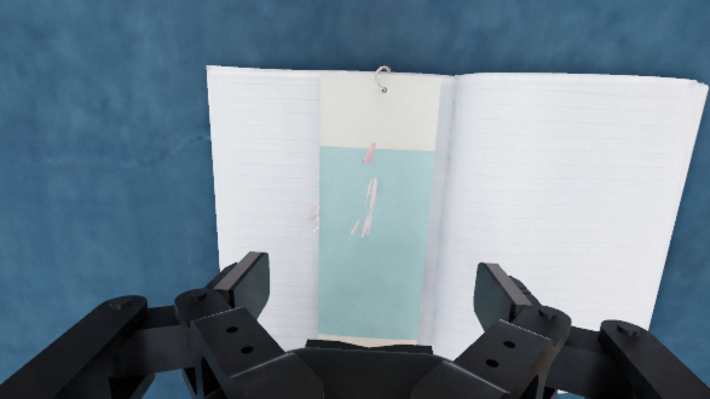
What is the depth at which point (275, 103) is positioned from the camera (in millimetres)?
225

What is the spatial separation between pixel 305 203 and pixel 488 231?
115 millimetres

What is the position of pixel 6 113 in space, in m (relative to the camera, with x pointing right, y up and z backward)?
(-0.221, 0.054, -0.242)

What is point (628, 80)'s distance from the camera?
20.3 cm

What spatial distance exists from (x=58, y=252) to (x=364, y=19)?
259 mm

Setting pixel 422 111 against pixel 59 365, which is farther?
pixel 422 111

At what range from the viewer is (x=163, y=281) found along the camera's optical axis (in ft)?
0.849

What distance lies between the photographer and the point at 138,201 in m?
0.248

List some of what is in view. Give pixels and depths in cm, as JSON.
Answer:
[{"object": "green cream strip", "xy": [374, 230], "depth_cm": 22.9}]

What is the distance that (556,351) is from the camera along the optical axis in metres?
0.088

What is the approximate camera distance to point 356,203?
226mm

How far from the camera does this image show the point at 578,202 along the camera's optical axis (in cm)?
21.5

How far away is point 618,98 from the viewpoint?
20.4 cm

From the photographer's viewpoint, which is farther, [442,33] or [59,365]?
[442,33]

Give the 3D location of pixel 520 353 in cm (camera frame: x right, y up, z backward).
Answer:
(3.5, -3.3, -7.4)

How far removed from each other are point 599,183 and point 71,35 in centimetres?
33.1

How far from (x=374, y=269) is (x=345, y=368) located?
0.518 ft

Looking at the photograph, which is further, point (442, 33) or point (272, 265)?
point (272, 265)
